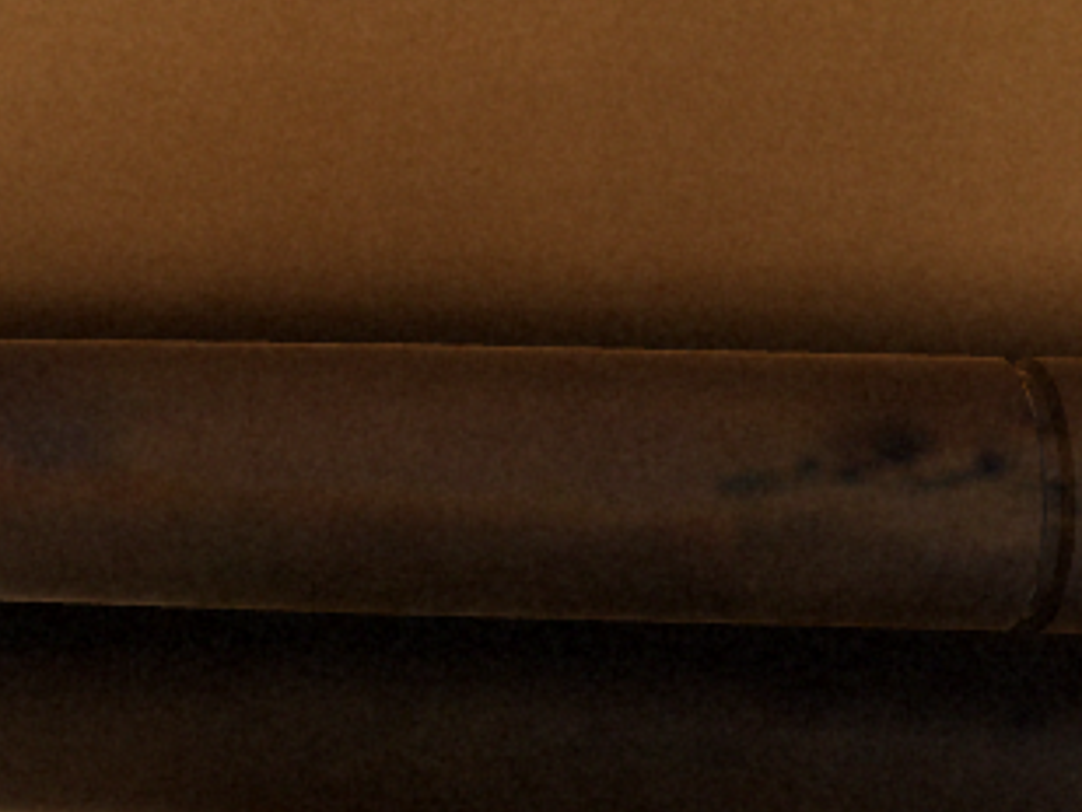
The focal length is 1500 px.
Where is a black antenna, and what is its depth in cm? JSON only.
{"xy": [15, 470], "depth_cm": 6.4}
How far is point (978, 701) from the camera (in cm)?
7.1
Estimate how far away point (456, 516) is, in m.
0.063
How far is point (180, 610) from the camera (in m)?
0.074
